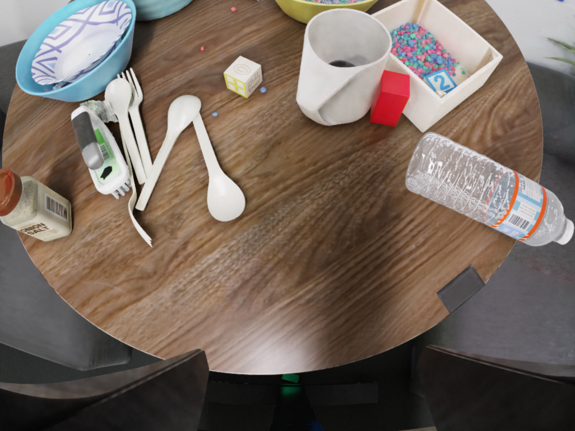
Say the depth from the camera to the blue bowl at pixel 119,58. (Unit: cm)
about 36.4cm
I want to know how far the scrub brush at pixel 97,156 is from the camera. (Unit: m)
about 0.305m
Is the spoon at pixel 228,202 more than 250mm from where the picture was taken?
yes
